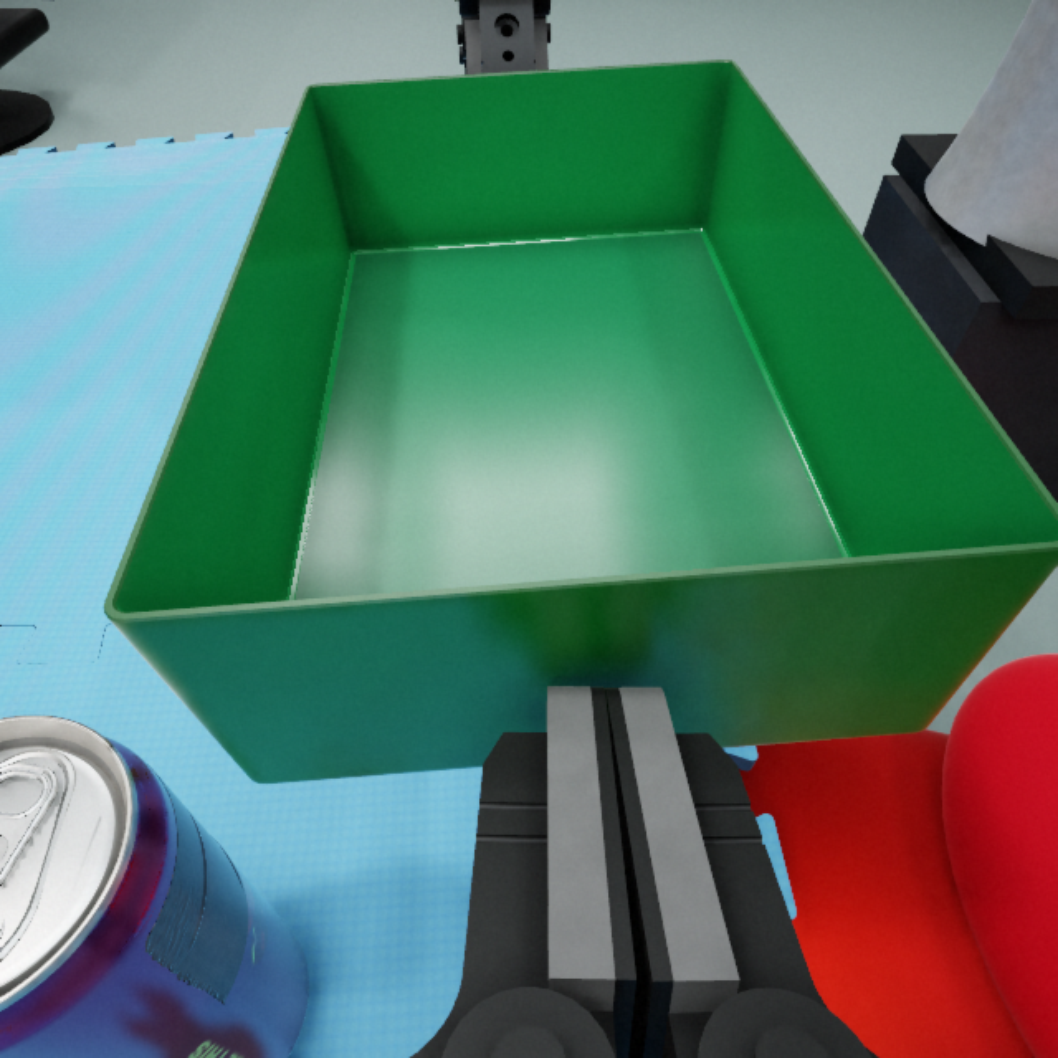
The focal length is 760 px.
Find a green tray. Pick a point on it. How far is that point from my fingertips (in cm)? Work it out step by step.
Where the fingertips would meet: at (603, 785), depth ~ 8.9 cm
Green tray: at (812, 498), depth ~ 14.5 cm
Ahead = object depth - fingertip depth = 14.5 - 8.9 = 5.6 cm
Right of the fingertips ~ 4.5 cm
Down from the fingertips ~ -3.6 cm
Distance = sqrt(ahead**2 + right**2 + down**2) = sqrt(5.6**2 + 4.5**2 + (-3.6)**2) = 8.0 cm
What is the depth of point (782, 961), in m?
0.063
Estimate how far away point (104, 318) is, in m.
0.489
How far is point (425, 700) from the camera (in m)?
0.095
